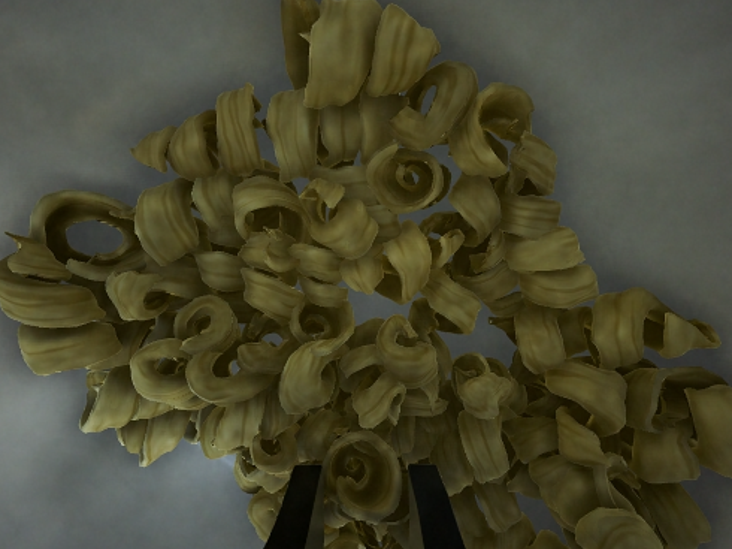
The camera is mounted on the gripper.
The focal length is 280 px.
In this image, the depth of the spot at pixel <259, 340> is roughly 8.1 cm.
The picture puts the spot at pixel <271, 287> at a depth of 7.3 cm.
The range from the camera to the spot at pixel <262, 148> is 7.8 cm.
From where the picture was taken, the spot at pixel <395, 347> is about 7.3 cm away.
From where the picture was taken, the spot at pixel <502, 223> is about 7.1 cm away.
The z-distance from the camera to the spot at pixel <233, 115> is 5.9 cm.
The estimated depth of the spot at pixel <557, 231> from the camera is 6.7 cm.
